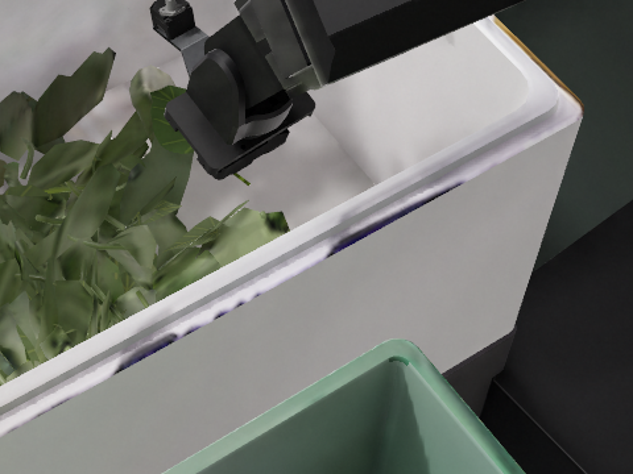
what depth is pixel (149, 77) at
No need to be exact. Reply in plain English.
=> From the lens, pixel (149, 77) is about 1.23m away.
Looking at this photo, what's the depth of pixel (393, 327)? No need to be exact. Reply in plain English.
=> Along the camera's viewing axis, pixel (393, 327) is 1.08m out.
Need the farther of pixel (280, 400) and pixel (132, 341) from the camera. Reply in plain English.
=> Comparing pixel (132, 341) and pixel (280, 400), the more distant object is pixel (280, 400).
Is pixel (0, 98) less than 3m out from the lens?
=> Yes.
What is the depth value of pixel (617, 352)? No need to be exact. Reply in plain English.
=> Measured from the camera, pixel (617, 352) is 1.34m away.
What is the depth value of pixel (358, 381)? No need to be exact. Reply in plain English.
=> Pixel (358, 381) appears at a camera distance of 0.70m.
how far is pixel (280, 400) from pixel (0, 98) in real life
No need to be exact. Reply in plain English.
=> The straight-line distance between pixel (0, 98) and pixel (280, 400) is 0.41m.
